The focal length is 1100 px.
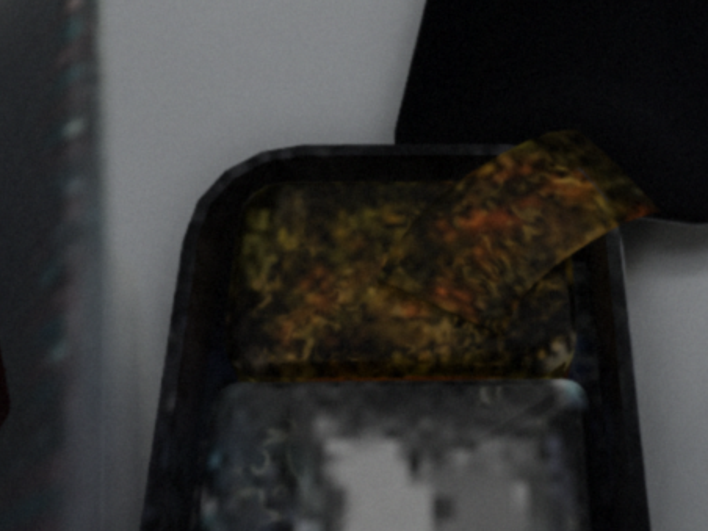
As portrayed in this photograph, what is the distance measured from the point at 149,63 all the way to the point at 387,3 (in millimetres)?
27

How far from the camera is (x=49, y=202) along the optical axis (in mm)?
117

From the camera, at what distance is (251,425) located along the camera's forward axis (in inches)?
3.56

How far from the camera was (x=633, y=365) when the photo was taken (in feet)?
0.295

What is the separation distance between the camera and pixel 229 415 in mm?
91

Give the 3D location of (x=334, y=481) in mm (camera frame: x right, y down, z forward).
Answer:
(-1, 16, 88)

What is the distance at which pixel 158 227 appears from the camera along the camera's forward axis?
11.2 centimetres

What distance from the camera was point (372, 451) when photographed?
0.089 m

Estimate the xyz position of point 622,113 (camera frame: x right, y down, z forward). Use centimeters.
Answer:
(2.7, -1.5, 10.7)

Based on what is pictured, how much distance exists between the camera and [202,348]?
0.328 feet

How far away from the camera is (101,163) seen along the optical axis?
0.381 feet

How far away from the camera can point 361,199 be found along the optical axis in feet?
0.327

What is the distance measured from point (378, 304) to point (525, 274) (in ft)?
0.042

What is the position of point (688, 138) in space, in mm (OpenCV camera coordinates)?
(33, -12, 105)
